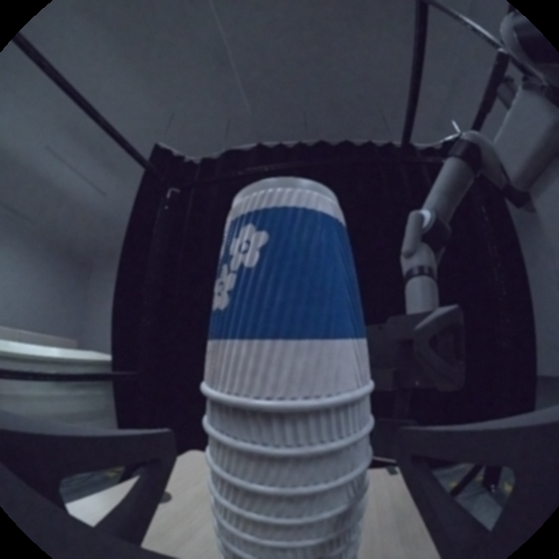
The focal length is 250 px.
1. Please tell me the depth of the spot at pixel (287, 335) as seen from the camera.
3.1 in
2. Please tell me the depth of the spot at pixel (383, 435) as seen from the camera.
7.4 in
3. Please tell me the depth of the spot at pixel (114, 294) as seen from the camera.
54.1 in
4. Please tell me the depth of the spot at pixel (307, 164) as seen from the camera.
54.8 in
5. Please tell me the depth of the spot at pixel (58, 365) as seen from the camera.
39.5 in
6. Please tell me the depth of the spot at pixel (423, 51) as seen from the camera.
22.6 in
